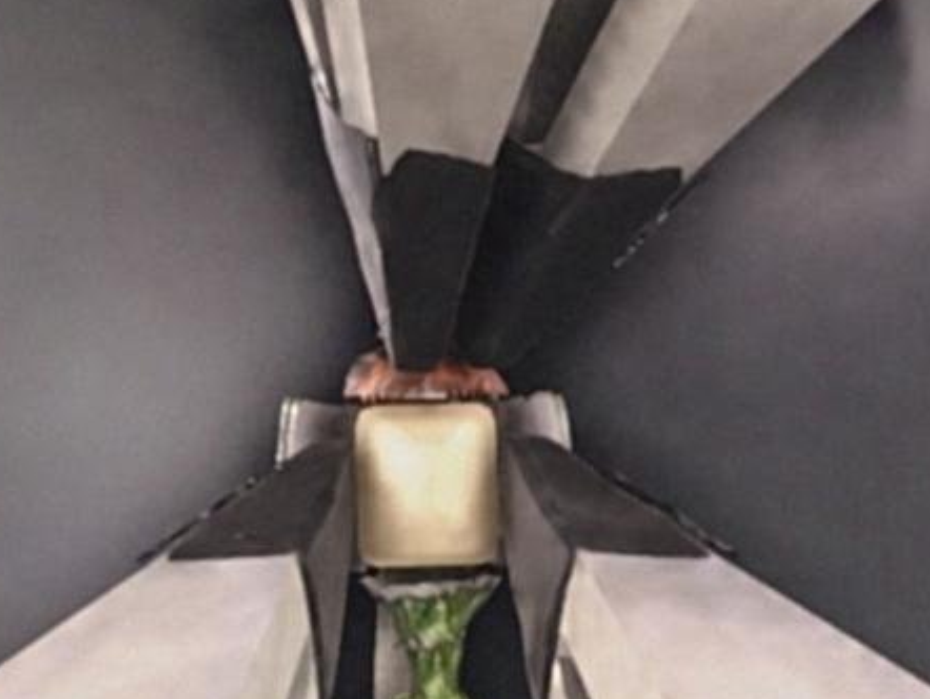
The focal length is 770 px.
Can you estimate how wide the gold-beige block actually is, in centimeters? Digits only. 1.5
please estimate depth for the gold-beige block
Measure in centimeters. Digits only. 8.1
